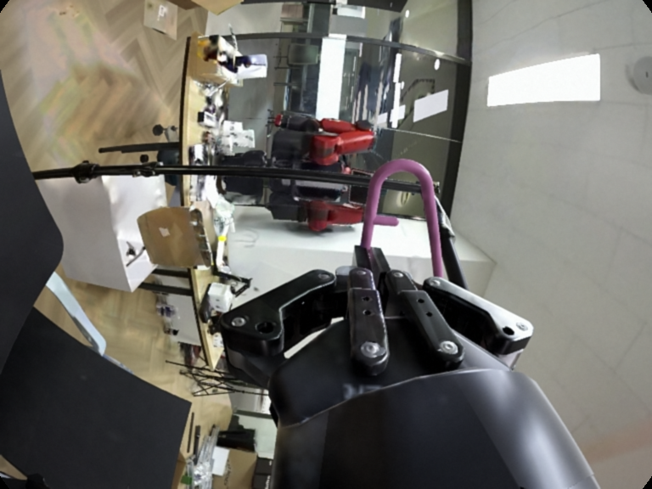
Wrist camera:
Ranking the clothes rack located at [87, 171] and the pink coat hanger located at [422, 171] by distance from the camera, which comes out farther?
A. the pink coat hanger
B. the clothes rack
B.
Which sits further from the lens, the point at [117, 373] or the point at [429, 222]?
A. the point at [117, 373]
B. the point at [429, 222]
A.
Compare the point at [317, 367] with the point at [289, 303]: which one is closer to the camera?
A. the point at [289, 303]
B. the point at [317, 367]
B.
